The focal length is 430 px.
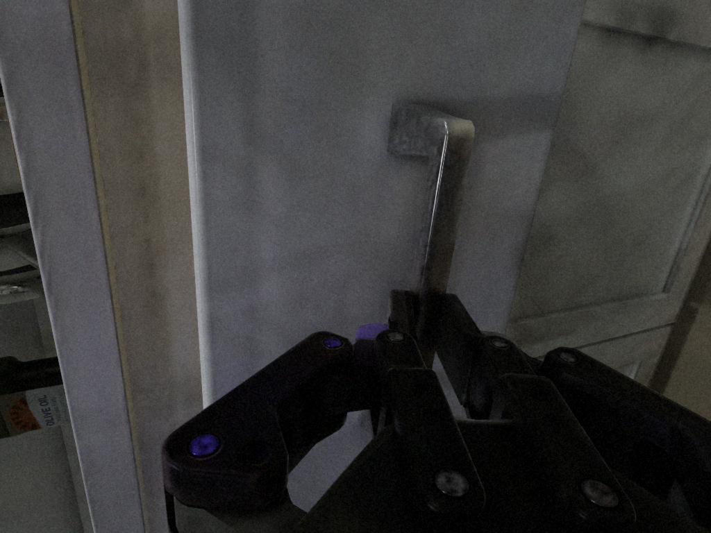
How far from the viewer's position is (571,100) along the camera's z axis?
0.439 metres

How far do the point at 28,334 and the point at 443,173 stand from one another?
103.5 cm

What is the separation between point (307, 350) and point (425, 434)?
4.3 centimetres

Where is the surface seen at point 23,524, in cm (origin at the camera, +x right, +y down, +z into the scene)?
(-79.7, 61.9, 103.5)

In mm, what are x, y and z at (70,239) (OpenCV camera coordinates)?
(-178, -17, 269)

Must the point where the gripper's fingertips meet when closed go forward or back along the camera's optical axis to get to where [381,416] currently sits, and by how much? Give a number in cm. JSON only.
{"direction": "back", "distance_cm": 6.4}

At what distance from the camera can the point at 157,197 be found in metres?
0.318

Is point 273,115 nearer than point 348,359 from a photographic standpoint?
No

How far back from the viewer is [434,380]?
0.102m

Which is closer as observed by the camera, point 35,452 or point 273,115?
point 273,115

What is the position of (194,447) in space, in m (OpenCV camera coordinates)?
(-0.030, 0.034, 0.081)

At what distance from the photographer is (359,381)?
12.4cm

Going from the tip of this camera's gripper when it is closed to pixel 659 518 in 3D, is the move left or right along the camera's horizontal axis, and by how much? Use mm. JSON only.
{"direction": "right", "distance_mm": 30}

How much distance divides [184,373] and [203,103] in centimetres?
30.6

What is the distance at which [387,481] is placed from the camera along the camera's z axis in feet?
0.268

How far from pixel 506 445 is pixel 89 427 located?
33.2cm

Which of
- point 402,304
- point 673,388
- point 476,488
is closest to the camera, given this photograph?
point 476,488

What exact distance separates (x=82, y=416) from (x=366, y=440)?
225 millimetres

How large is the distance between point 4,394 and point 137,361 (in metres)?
0.487

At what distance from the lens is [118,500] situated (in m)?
0.353

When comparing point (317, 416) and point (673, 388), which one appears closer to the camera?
point (317, 416)

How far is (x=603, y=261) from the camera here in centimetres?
56.6

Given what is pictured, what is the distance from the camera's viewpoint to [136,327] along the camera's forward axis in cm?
34.7

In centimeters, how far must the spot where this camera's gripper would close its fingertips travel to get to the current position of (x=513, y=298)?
7.9

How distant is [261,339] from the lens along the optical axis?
6.77 inches

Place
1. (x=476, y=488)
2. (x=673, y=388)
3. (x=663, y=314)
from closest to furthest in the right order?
1. (x=476, y=488)
2. (x=663, y=314)
3. (x=673, y=388)

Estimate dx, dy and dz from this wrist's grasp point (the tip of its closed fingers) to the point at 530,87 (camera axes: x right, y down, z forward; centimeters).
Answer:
(4.7, -9.4, 0.7)
